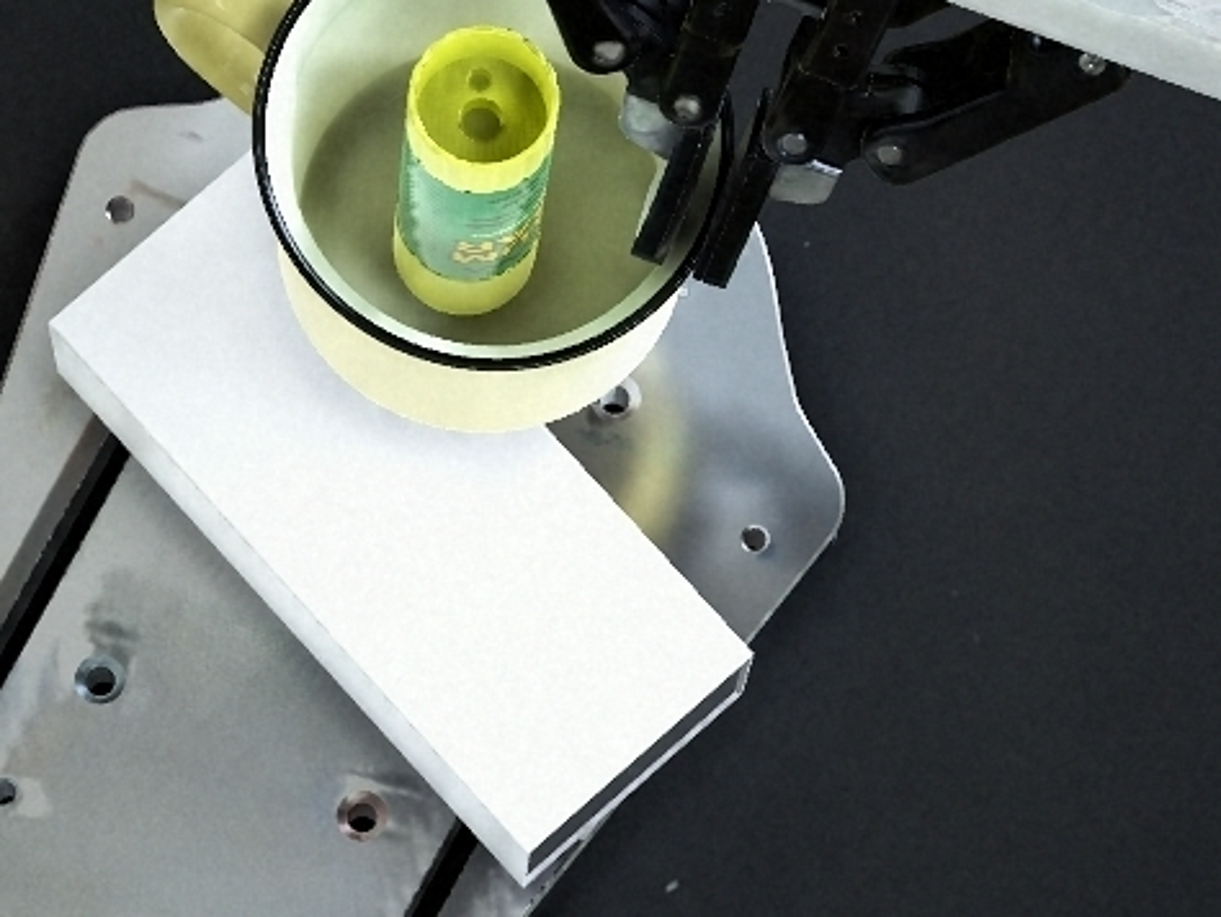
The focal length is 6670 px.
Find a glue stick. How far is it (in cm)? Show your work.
Pixel: (464, 222)
Opposite edges: (401, 144), (551, 161)
Span in the image = sqrt((551 - 401)**2 + (161 - 144)**2) = 151 px
True span ~ 2.9 cm
Distance = focal length * true span / span in the image = 6670 * 2.9 / 151 = 128.1 cm
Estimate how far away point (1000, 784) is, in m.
1.468
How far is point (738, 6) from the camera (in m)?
1.262
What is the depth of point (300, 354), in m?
1.423
